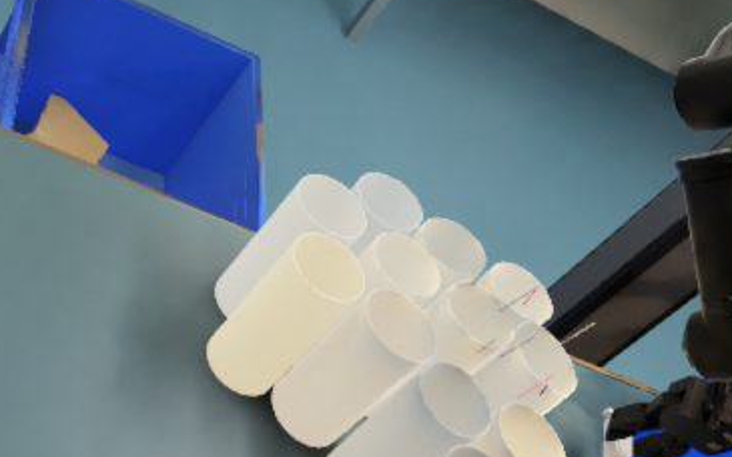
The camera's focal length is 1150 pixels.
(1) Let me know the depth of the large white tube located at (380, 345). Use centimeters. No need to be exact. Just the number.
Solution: 112
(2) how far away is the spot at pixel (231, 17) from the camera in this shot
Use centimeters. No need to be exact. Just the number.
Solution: 313
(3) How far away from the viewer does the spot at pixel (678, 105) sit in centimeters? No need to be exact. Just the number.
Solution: 121
